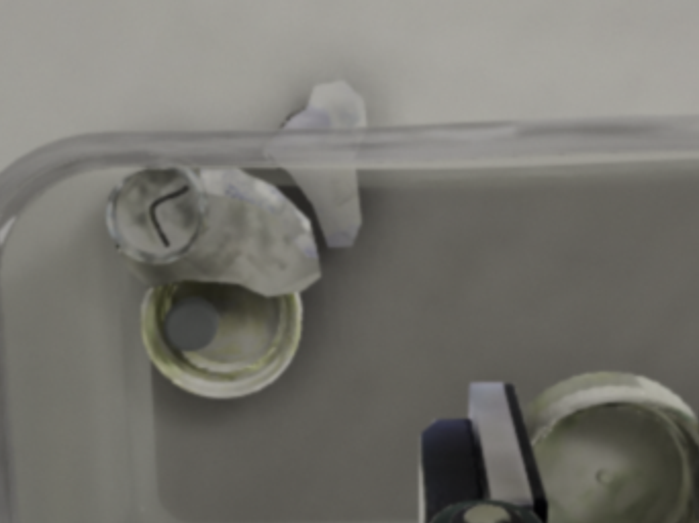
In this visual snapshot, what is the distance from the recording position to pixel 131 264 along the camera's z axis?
0.746 feet

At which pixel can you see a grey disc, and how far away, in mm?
[197, 321], 229 mm

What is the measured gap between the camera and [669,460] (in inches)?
6.46

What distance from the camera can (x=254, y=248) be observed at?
0.225 m

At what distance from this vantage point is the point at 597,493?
0.166 m

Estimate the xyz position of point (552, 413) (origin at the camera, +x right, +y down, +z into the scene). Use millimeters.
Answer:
(28, 21, 154)

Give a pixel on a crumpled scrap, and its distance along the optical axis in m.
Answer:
(270, 238), 0.224 m

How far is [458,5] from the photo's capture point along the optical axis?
0.730ft

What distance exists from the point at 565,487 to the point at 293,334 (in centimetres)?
8.4

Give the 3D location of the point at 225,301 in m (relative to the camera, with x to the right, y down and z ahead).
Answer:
(-0.025, 0.008, 0.238)

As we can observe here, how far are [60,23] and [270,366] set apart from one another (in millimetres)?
81

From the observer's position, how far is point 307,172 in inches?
8.89

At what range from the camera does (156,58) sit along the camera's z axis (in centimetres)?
22.8

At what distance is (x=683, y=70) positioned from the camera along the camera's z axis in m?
0.225

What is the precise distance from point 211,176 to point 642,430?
100 millimetres
